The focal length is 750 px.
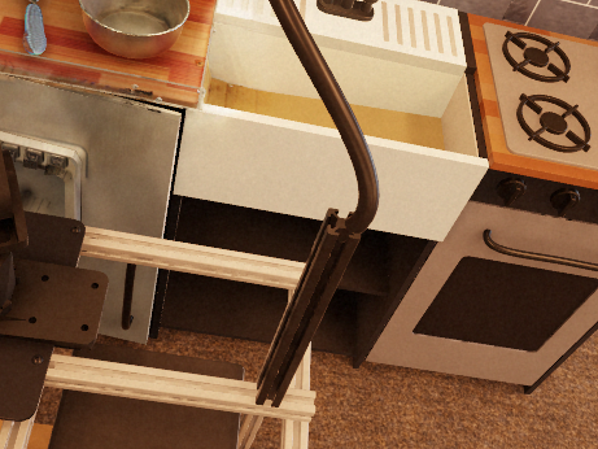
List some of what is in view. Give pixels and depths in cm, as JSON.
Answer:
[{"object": "oven", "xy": [461, 323], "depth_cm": 113.0}, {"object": "blue handled spoon", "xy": [30, 35], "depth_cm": 77.4}]

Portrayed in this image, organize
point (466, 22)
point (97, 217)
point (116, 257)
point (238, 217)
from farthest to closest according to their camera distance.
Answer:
point (238, 217) → point (466, 22) → point (97, 217) → point (116, 257)

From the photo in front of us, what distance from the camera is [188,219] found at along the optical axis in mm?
1104

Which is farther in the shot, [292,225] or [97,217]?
[292,225]

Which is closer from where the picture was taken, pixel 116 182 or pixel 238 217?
pixel 116 182

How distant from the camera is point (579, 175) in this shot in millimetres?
855

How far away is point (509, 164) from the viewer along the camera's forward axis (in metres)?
0.839

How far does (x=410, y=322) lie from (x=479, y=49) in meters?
0.409

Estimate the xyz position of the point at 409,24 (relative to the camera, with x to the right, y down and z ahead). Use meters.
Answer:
(0.141, -0.257, 0.965)

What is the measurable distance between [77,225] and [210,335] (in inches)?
23.15

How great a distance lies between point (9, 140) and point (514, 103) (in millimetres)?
585

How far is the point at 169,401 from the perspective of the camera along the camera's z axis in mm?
601

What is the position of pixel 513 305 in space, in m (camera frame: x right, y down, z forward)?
(0.308, 0.117, 1.088)

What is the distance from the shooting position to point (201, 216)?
1114mm

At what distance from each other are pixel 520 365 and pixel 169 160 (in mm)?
695

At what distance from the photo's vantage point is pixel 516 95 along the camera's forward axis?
914 millimetres

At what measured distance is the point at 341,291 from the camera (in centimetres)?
129.7

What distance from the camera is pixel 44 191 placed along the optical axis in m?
0.927
